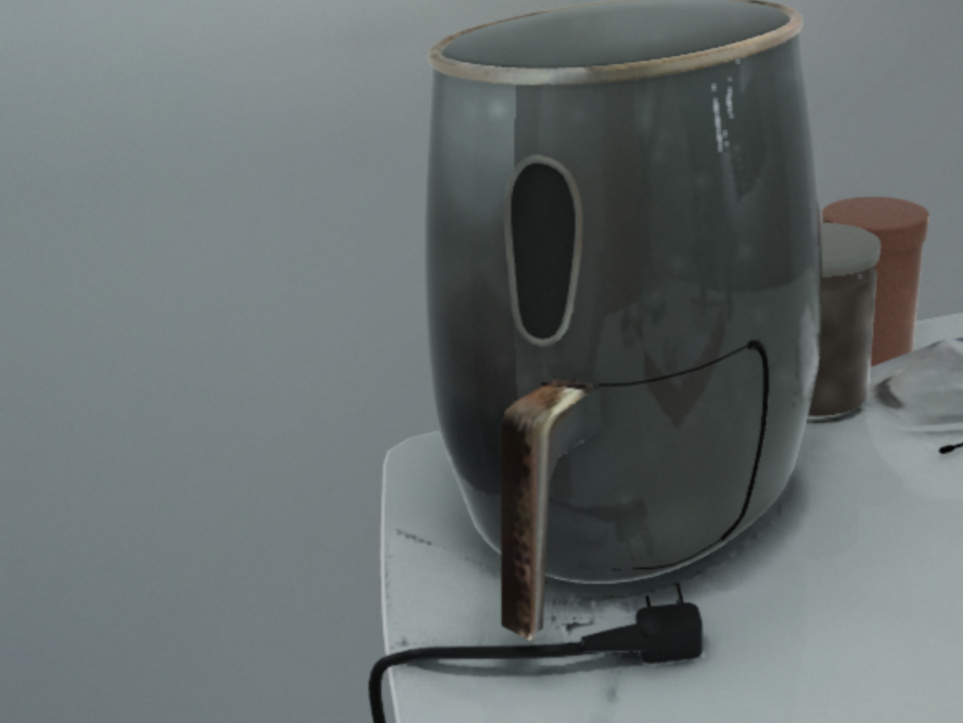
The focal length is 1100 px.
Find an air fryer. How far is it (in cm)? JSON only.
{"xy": [627, 241], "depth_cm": 51.7}
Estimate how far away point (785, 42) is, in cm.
55.4
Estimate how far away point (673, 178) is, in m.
0.515
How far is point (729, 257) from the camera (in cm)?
54.7
